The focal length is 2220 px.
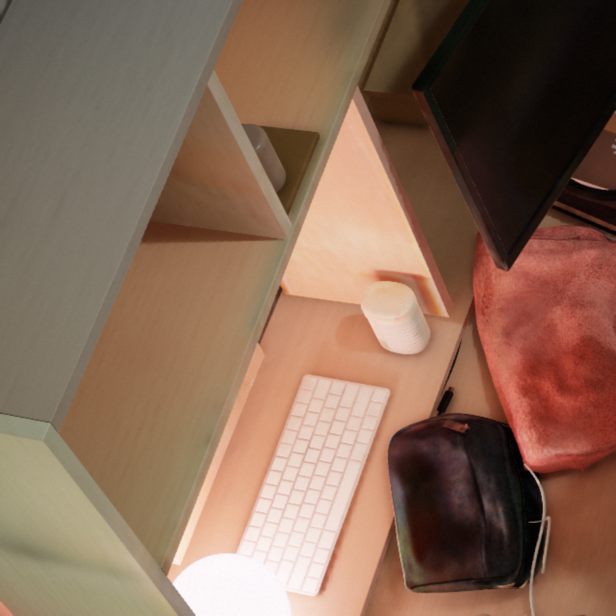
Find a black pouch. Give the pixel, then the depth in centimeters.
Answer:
(448, 530), 252.5 centimeters

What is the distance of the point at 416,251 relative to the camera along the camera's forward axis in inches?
102.50

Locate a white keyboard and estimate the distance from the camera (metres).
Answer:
(328, 432), 2.671 metres

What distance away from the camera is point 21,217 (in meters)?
2.000

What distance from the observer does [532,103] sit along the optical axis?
98.77 inches

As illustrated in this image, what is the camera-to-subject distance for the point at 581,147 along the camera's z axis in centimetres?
261.3

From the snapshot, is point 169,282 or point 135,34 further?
point 169,282

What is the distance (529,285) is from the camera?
2683mm

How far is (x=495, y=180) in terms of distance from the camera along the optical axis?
8.171ft

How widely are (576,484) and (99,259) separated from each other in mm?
831

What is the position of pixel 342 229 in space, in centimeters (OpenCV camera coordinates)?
(4.0, -9.3, 261.7)

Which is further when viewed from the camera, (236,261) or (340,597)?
(340,597)

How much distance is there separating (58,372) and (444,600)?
79.3 cm

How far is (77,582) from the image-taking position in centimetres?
215.5

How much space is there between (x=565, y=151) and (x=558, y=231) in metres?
0.149

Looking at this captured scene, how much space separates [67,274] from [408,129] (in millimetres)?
1035

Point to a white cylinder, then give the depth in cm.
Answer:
(397, 342), 268.2 cm

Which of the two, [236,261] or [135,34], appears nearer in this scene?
[135,34]

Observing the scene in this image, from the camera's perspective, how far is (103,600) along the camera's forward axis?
217.4cm

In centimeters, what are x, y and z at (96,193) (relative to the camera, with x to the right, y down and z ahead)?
(-18.9, -10.2, 198.9)
